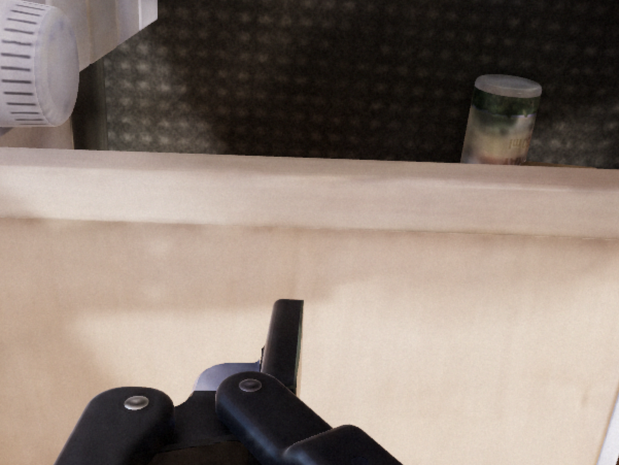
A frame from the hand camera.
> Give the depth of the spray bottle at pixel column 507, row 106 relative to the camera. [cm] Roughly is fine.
84 centimetres
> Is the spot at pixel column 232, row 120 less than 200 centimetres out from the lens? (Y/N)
Y
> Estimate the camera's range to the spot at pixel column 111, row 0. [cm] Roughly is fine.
56 centimetres
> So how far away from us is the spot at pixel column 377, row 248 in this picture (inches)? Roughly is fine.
9 inches
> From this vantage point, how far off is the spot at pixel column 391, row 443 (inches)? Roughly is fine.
11 inches
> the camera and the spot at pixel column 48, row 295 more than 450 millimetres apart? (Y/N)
N
